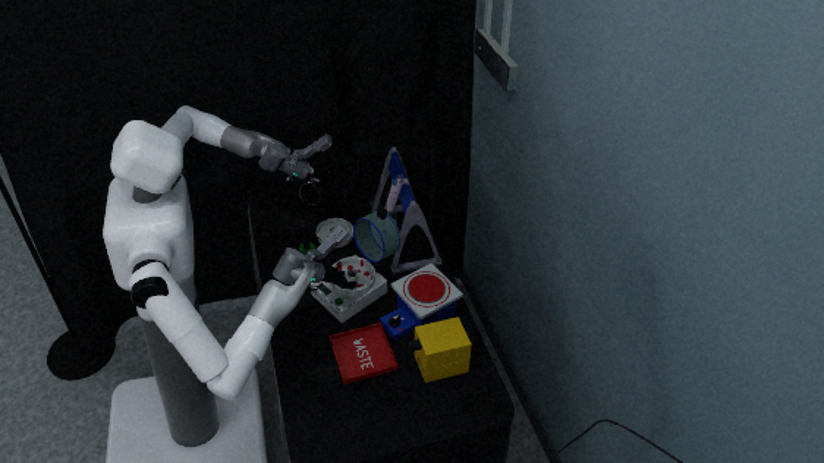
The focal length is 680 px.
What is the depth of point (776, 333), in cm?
118.8
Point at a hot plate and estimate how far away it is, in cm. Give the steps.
Position in the image: (396, 318)
Edge pixels: (380, 320), (452, 284)
Size in the image = sqrt((452 - 380)^2 + (320 - 284)^2) = 80 px
True size ≈ 23.9 cm
Distance from the camera = focal length * true size / size in the image = 680 * 23.9 / 80 = 203.1 cm
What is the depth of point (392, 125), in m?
2.575
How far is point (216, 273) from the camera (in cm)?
292.1
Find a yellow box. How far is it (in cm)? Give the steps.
Position in the image: (436, 340)
Edge pixels: (435, 322), (448, 376)
Size in the image = sqrt((448 - 435)^2 + (376 - 322)^2) = 56 px
True size ≈ 15.2 cm
Distance from the camera = focal length * true size / size in the image = 680 * 15.2 / 56 = 184.6 cm
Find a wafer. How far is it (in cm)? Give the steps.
Position in the image: (427, 292)
Edge pixels: (407, 288), (445, 288)
Size in the image = 445 - 407 = 38 px
True size ≈ 11.0 cm
Distance from the camera = focal length * true size / size in the image = 680 * 11.0 / 38 = 196.8 cm
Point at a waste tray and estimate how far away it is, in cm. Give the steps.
Position in the image: (362, 362)
Edge pixels: (335, 360), (390, 345)
Size in the image = sqrt((390 - 335)^2 + (360 - 345)^2) = 57 px
True size ≈ 16.0 cm
Distance from the camera = focal length * true size / size in the image = 680 * 16.0 / 57 = 190.9 cm
